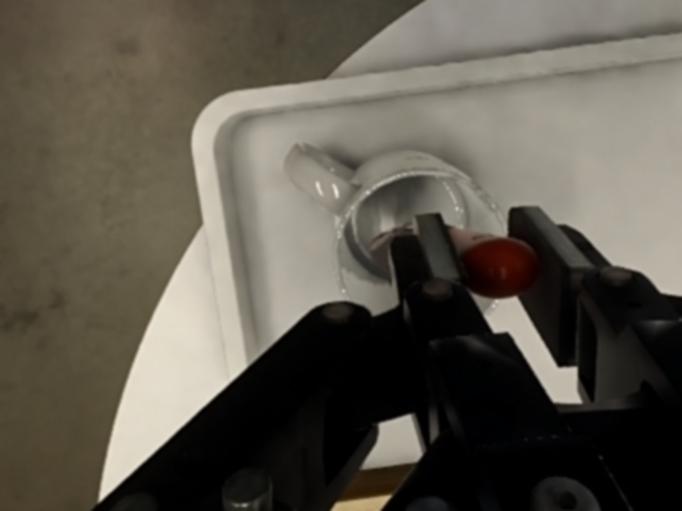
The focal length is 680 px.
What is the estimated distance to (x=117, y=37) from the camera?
3.526ft

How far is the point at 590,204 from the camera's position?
0.402 meters

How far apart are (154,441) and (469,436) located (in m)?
0.392

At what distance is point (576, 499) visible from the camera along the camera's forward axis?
6.9cm

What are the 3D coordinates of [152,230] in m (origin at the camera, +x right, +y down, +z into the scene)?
(-0.319, -0.050, 1.160)

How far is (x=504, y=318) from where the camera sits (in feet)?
1.372

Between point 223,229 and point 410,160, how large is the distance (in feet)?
0.369

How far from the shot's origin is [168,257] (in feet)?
3.846

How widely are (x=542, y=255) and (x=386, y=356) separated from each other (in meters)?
0.045

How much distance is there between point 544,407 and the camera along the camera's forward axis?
0.087 metres

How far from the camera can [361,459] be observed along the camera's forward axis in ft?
0.406

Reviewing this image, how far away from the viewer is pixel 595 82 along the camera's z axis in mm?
385

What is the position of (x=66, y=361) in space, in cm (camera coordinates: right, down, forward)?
(-47.2, 17.0, 121.9)

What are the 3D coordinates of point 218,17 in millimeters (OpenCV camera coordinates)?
(-201, -394, 1067)

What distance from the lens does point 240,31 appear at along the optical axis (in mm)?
1073
